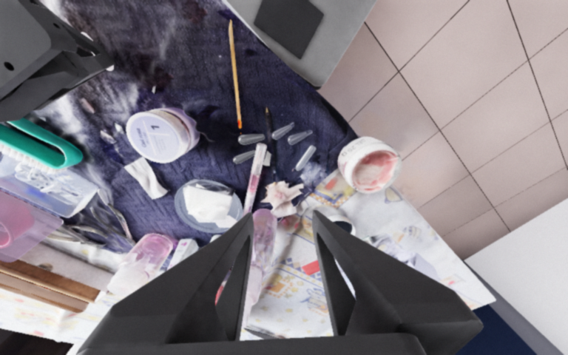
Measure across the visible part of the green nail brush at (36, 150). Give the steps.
Real size ≈ 4.6 cm
Endpoints: (29, 166), (46, 130)
Apparent size = √((46 − 29)² + (166 − 130)²) = 40 px
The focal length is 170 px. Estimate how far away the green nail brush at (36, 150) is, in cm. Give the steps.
Distance from the camera = focal length × real size ÷ apparent size = 170 × 4.6 ÷ 40 = 19.5 cm
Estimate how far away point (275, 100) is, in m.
0.193
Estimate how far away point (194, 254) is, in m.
0.061
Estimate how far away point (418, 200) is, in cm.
121.9
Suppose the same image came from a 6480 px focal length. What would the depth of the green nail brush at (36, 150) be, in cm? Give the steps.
Distance from the camera = focal length × real size ÷ apparent size = 6480 × 4.6 ÷ 40 = 745.2 cm
